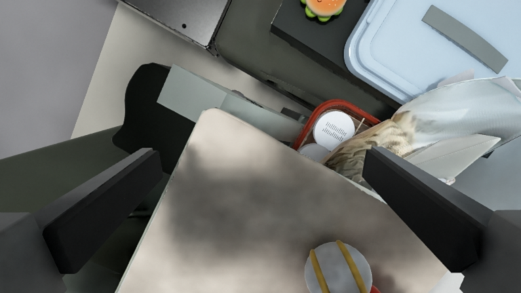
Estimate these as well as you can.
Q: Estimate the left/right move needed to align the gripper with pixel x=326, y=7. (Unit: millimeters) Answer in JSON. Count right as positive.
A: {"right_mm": 78}
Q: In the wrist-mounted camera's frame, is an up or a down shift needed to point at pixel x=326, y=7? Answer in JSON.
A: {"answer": "up"}
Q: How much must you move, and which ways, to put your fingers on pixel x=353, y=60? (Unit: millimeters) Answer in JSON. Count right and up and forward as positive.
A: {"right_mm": 123, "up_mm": 47, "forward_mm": 227}
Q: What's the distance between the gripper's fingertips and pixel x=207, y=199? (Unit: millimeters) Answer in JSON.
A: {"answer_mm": 57}
